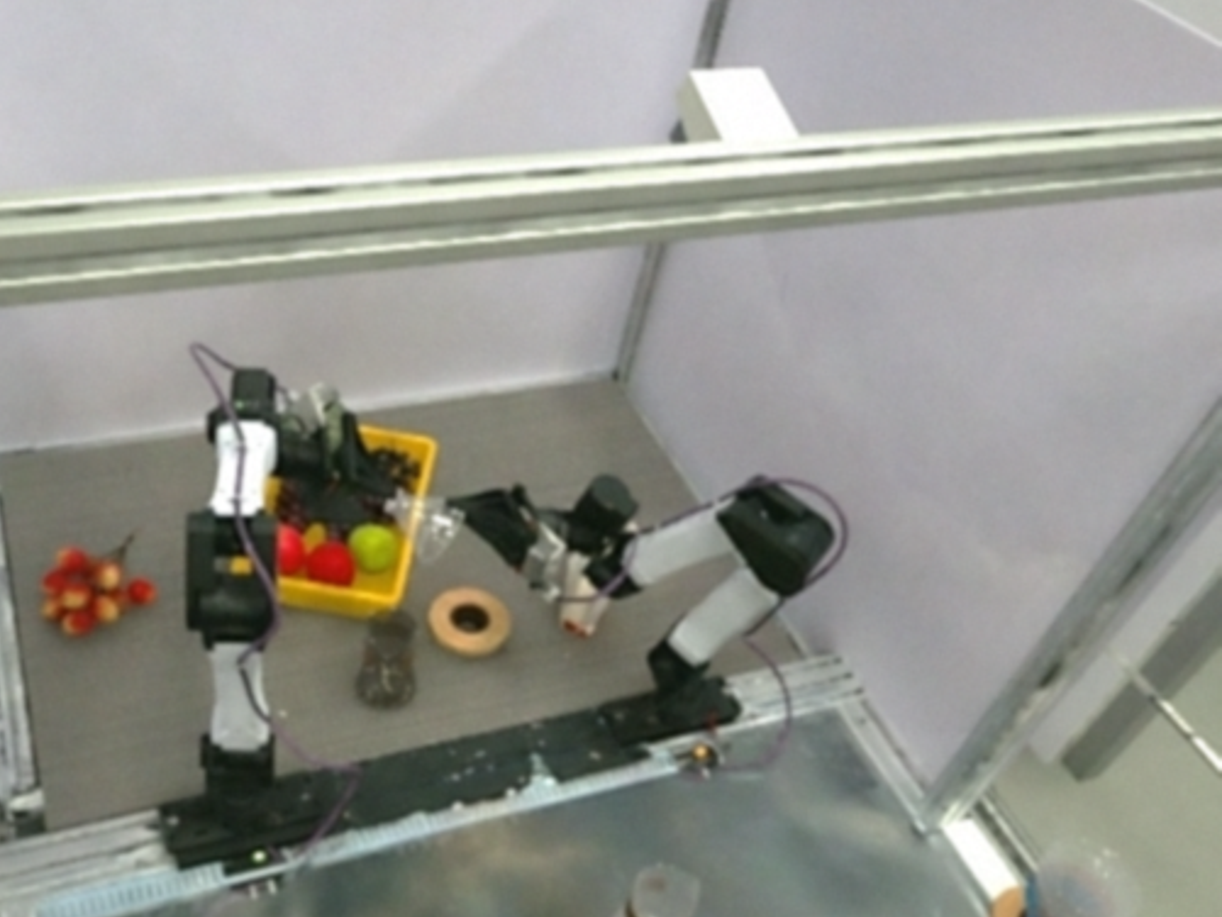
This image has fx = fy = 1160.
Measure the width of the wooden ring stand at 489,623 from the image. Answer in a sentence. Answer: The width across the wooden ring stand at 489,623 works out to 0.12 m.
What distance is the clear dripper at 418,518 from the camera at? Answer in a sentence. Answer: The distance between the lens and the clear dripper at 418,518 is 1.49 m.
